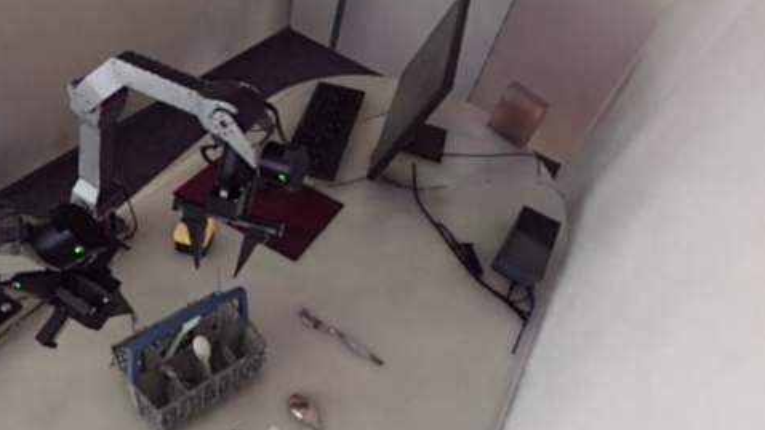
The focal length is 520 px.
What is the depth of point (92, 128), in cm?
84.2
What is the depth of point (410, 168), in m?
1.522
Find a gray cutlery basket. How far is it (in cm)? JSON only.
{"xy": [183, 362], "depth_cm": 90.9}
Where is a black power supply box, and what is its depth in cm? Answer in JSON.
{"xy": [540, 235], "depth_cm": 138.2}
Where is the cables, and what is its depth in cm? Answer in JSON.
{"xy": [477, 272], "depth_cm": 129.9}
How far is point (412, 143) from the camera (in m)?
1.579
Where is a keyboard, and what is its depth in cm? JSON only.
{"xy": [338, 103], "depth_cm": 160.4}
